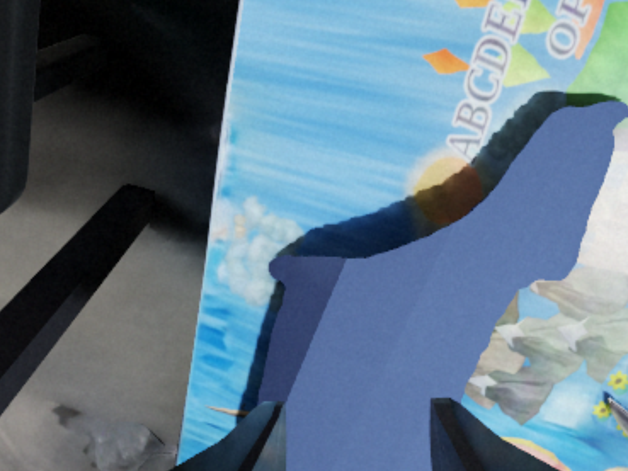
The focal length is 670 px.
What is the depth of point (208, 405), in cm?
40.8
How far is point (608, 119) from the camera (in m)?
0.315
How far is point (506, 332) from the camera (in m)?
0.378
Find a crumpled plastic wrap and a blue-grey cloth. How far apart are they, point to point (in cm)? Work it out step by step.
Crumpled plastic wrap: at (121, 454), depth ≈ 113.9 cm
Blue-grey cloth: at (428, 300), depth ≈ 33.9 cm
Difference across the image ≈ 51.2 cm
Depth difference = 113.9 - 33.9 = 80.0 cm
Total distance = sqrt(difference across the image^2 + depth difference^2) = sqrt(51.2^2 + 80.0^2) = 95.0 cm
